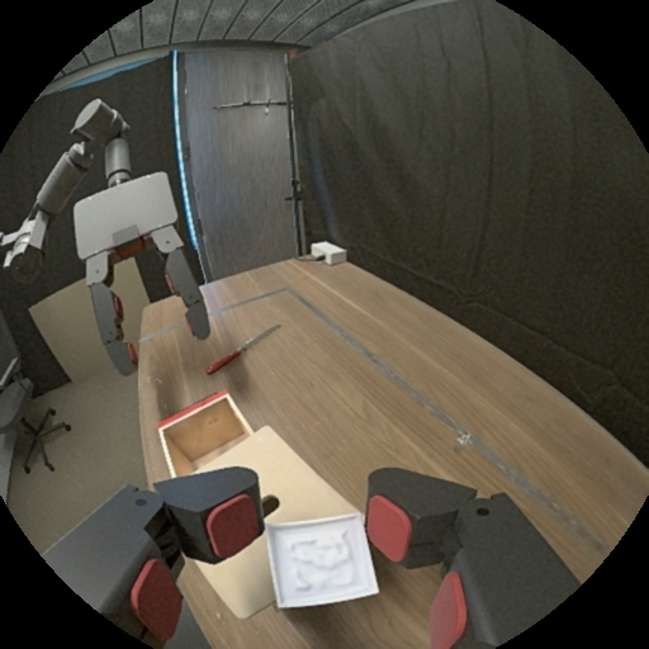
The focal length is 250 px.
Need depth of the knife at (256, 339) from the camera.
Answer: Roughly 551 mm from the viewpoint.
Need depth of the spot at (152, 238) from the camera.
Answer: Roughly 309 mm from the viewpoint.
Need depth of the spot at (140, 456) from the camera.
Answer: Roughly 1060 mm from the viewpoint.
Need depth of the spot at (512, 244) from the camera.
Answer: Roughly 394 mm from the viewpoint.
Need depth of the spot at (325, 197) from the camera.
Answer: Roughly 850 mm from the viewpoint.
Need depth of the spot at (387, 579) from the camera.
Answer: Roughly 180 mm from the viewpoint.
